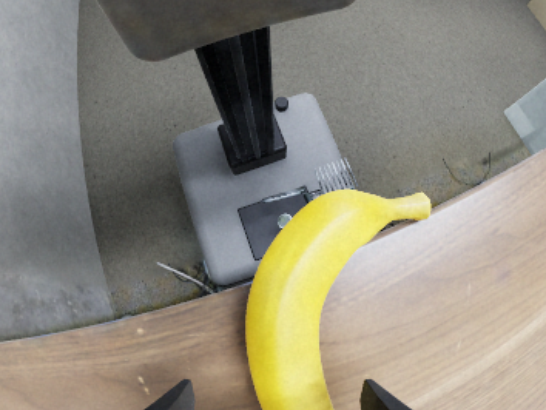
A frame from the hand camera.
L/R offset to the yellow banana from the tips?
0.8 centimetres to the right.
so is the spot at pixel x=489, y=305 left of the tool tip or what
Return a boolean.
False
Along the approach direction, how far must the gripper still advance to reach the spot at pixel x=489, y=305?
Roughly 5.5 centimetres.
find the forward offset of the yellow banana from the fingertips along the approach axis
Roughly 2.6 centimetres.
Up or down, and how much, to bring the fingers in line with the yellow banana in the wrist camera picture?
1.2 centimetres up.
